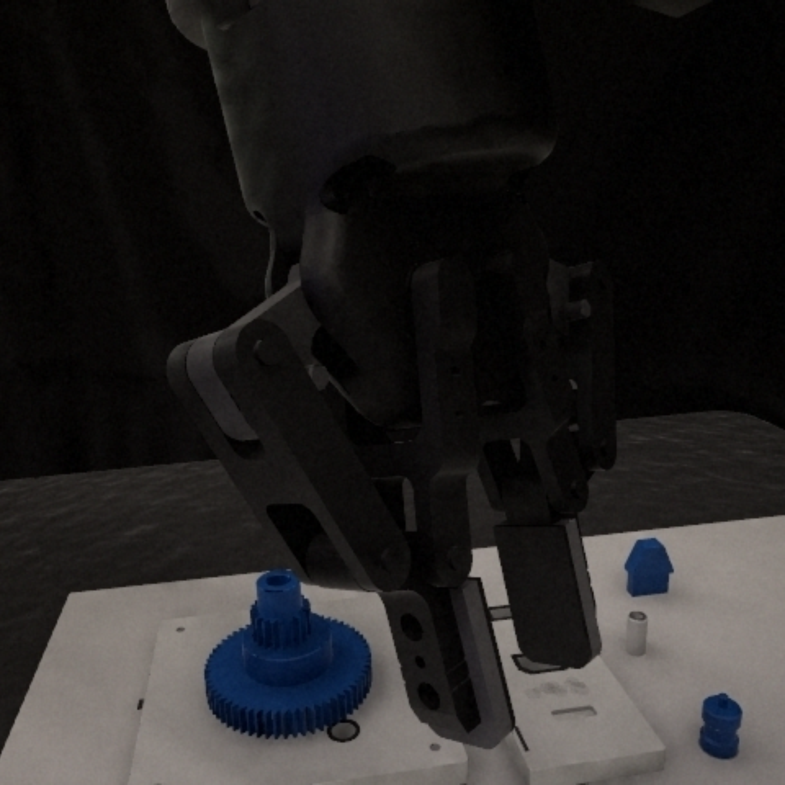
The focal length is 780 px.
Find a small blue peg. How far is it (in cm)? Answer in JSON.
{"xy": [717, 730], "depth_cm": 26.2}
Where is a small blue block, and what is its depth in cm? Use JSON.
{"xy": [646, 553], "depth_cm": 35.6}
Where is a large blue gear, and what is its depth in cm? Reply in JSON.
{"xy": [342, 676], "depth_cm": 28.2}
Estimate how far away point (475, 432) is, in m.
0.167
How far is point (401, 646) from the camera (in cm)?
17.4
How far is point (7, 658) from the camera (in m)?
0.342
